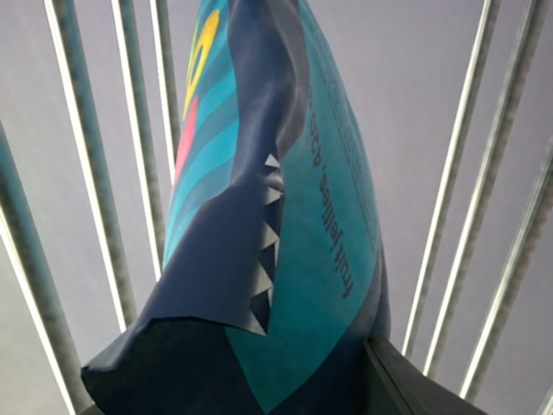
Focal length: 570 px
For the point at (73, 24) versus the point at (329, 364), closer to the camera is the point at (329, 364).
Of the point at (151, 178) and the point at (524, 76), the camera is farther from the point at (151, 178).
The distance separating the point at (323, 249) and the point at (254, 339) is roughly 2.2 centimetres.
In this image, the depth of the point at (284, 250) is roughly 9.4 centimetres.
